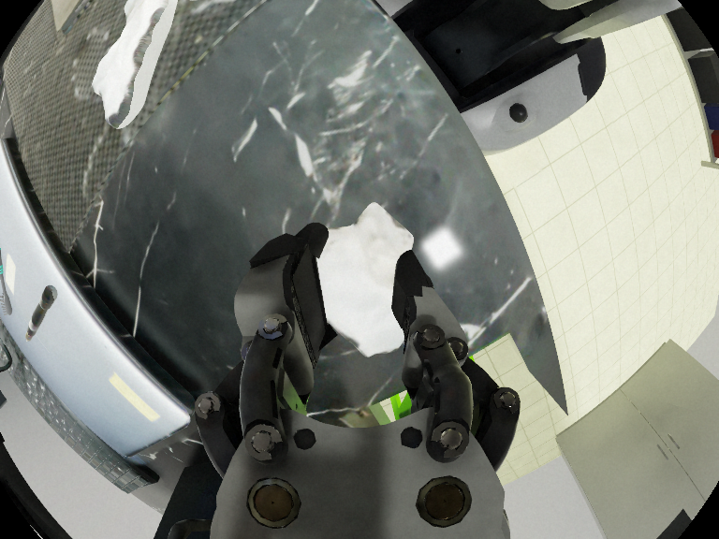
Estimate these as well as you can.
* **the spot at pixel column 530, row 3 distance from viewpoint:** 35.4 cm
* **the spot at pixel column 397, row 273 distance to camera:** 11.4 cm
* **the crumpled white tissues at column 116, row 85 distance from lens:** 10.5 cm
